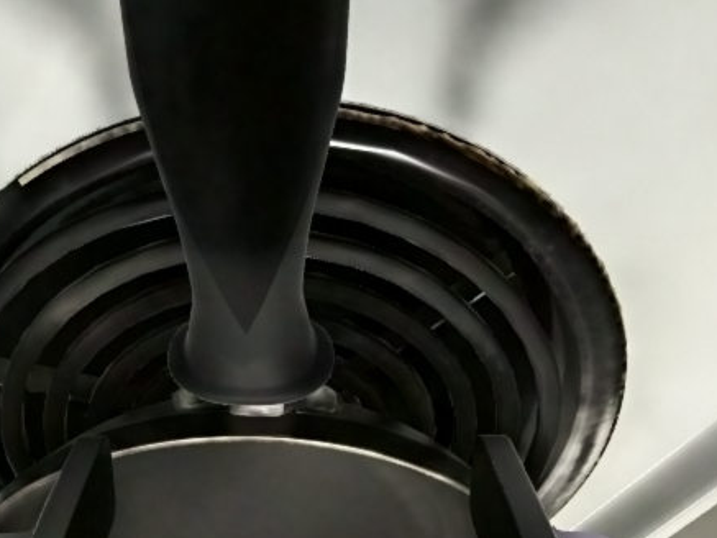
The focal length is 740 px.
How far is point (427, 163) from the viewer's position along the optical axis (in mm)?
203

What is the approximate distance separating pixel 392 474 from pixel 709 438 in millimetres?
114

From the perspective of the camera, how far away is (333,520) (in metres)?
0.27

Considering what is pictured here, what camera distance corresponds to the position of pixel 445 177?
0.21m

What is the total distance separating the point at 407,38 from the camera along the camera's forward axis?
0.19 m

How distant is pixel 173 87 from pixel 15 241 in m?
0.13

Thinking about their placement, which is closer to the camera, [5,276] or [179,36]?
[179,36]

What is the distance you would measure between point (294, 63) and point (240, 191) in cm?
2.5

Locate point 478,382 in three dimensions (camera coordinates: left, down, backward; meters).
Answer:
(-0.047, 0.044, -0.303)

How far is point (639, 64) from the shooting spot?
195 millimetres

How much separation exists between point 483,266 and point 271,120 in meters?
0.12

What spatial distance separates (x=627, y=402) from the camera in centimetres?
27.0

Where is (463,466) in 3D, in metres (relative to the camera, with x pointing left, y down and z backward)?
(-0.029, 0.056, -0.221)

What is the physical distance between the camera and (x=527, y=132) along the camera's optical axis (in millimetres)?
204

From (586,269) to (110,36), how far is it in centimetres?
15.1

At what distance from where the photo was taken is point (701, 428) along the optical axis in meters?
0.28

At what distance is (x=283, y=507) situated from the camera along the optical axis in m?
0.27

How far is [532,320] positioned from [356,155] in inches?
2.92

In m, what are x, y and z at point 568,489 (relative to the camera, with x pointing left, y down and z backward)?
(-0.077, 0.081, -0.291)
